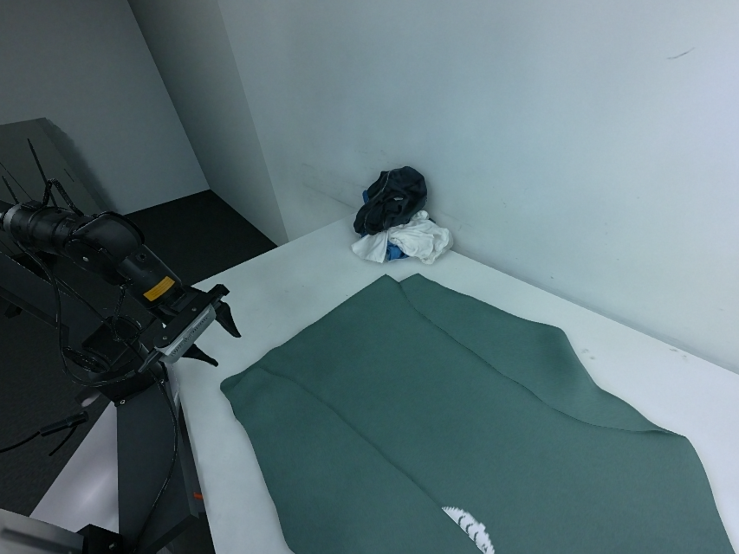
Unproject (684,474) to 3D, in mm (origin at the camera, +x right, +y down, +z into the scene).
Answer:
(406, 258, 398)

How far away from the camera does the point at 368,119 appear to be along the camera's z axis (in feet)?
2.97

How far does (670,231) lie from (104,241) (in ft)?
2.75

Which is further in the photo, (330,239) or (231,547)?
(330,239)

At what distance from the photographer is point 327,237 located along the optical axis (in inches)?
39.50

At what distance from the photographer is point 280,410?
1.609ft

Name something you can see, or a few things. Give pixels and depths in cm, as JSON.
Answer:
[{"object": "white crumpled garment", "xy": [433, 238], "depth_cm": 81.6}, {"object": "black crumpled garment", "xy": [397, 190], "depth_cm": 85.3}]

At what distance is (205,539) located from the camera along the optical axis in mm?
641

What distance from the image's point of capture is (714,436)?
445mm

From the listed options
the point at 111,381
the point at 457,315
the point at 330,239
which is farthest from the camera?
the point at 330,239

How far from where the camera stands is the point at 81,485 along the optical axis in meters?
0.42

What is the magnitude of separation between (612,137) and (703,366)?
0.43m

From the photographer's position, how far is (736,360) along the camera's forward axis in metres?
0.53

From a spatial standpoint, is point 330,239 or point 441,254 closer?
point 441,254

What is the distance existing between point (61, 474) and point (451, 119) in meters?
1.07

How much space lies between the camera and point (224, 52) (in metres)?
1.50

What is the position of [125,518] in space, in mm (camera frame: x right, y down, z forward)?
(-349, 342, 361)

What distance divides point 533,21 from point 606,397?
2.121ft
